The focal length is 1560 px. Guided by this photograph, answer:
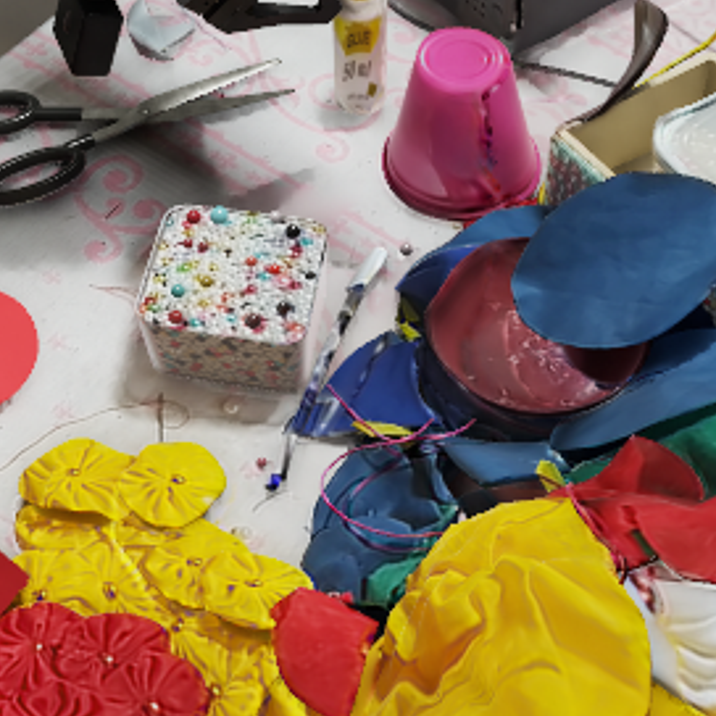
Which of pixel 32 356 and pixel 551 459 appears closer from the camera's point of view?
pixel 551 459

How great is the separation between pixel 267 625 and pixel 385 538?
2.84 inches

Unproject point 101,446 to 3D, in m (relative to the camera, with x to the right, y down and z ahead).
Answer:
(-0.134, 0.046, 0.810)

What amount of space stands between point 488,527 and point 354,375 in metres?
0.183

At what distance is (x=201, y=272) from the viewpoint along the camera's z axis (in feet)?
2.724

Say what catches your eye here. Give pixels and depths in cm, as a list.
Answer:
- red fabric scrap (709, 530): 67.5 cm
- pink plastic cup (454, 130): 87.4 cm

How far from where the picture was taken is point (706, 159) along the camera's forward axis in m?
0.830

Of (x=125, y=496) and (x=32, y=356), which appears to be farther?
(x=32, y=356)

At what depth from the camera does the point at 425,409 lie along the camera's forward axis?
2.672ft

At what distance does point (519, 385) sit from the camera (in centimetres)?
82.4

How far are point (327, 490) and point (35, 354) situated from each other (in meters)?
0.186

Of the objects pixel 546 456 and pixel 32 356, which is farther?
pixel 32 356

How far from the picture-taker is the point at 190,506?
0.790 m

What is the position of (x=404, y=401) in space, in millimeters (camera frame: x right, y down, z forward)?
(24, 23, 823)

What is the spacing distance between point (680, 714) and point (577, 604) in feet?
0.201

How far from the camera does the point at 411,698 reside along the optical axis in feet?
2.206

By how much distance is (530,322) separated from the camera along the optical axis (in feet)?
2.647

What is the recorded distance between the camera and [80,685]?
0.730 meters
